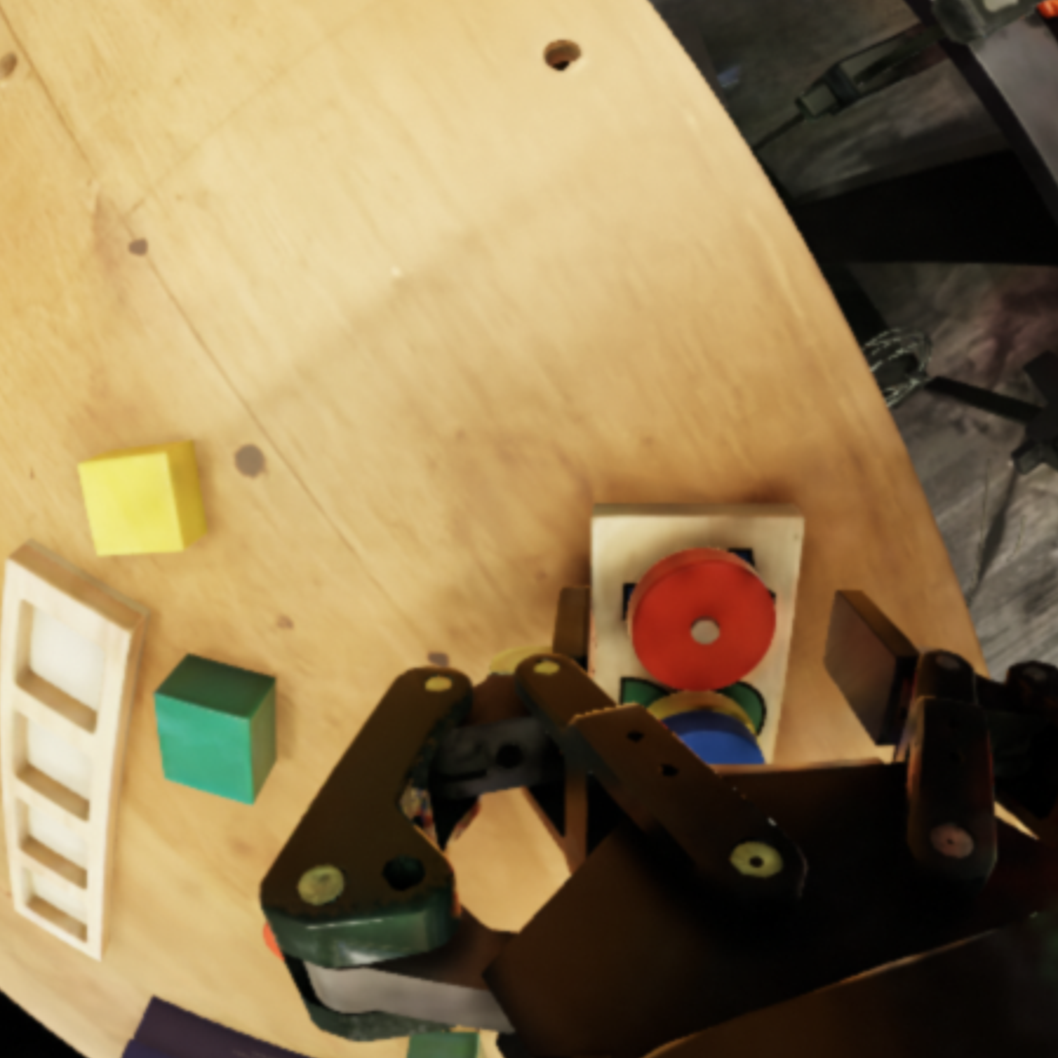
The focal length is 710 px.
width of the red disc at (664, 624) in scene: 3.6 cm
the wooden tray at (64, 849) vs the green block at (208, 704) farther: The wooden tray
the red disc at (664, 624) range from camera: 17.0 cm
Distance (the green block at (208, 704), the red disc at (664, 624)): 12.9 cm
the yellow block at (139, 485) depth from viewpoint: 15.7 cm
